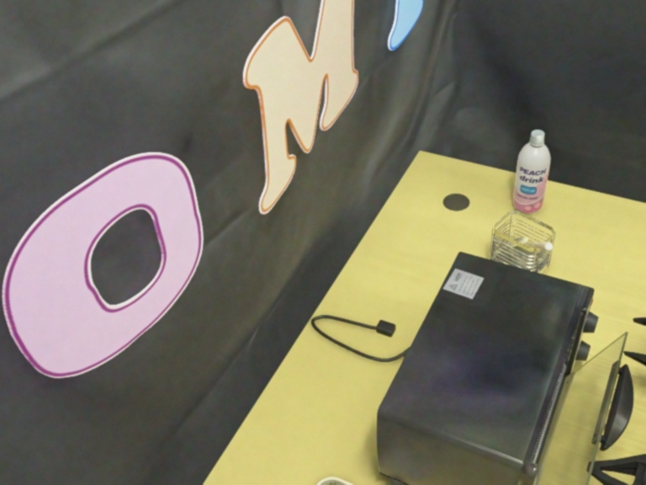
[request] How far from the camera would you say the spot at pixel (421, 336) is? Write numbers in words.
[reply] one hundred eight centimetres
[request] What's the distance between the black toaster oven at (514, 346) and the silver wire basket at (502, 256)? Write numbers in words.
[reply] forty-four centimetres
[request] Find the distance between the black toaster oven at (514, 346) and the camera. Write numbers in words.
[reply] one hundred five centimetres
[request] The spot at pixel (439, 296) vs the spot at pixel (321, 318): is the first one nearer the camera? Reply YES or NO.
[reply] YES
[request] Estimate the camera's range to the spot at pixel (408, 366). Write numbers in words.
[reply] one hundred four centimetres
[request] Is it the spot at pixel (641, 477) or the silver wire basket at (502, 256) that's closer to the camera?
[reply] the spot at pixel (641, 477)
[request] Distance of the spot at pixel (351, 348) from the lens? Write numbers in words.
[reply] one hundred thirty-three centimetres
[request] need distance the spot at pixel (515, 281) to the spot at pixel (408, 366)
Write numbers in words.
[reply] twenty-four centimetres
